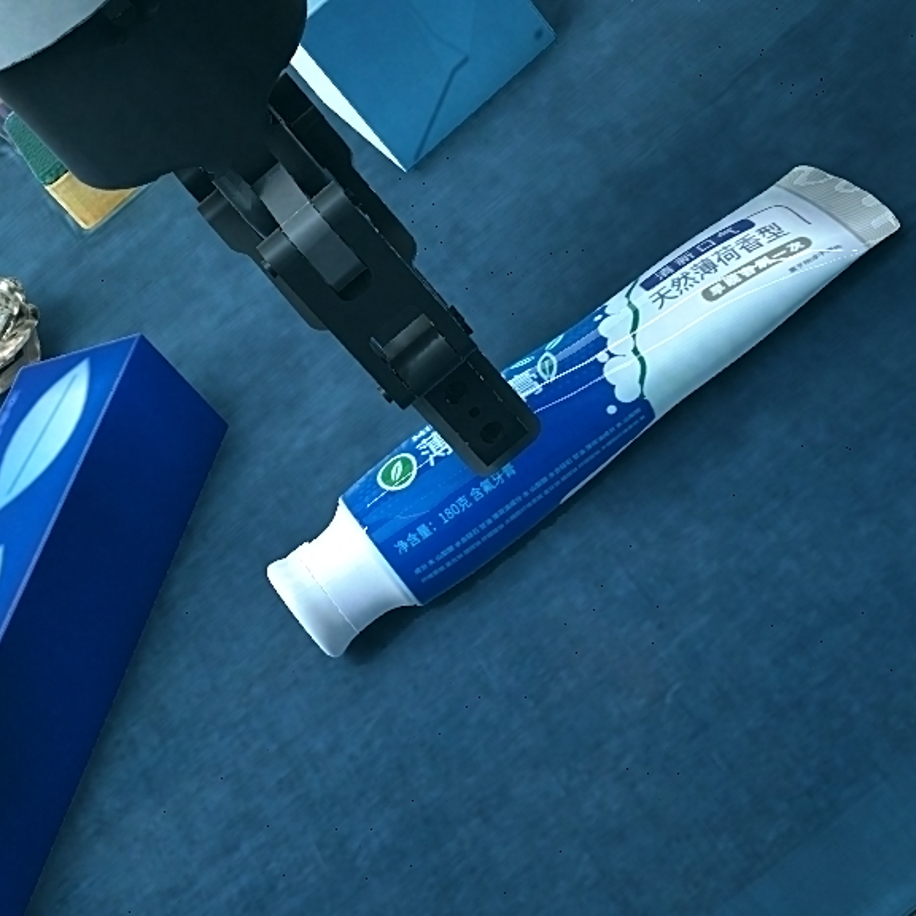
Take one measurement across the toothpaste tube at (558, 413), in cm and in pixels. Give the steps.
Real size ≈ 19.8 cm
Edge pixels: (296, 618), (853, 184)
Apparent size = √((853 - 296)² + (618 - 184)²) = 706 px
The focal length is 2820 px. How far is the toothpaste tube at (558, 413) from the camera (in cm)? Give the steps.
Distance = focal length · real size / apparent size = 2820 · 19.8 / 706 = 79.1 cm
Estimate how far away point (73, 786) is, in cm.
83.1
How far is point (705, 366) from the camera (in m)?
0.77
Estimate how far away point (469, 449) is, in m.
0.73
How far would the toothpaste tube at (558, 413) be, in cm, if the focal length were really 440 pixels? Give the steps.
Distance = focal length · real size / apparent size = 440 · 19.8 / 706 = 12.3 cm
